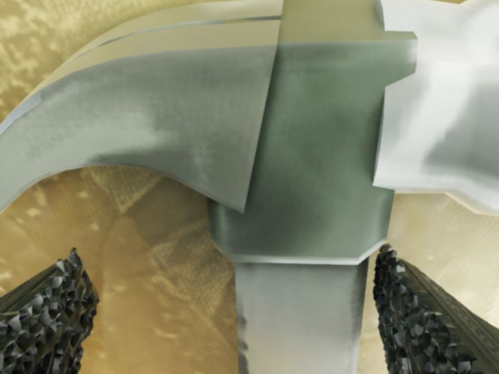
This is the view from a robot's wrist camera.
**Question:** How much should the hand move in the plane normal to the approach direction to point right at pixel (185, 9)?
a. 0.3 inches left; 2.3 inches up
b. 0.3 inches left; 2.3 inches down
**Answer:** a

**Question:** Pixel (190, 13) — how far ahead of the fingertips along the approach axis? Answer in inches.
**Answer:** 0.3 inches

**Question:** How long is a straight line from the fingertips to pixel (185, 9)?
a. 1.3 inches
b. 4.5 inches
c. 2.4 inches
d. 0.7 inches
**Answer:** c

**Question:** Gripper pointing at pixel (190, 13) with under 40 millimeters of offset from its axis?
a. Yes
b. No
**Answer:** b

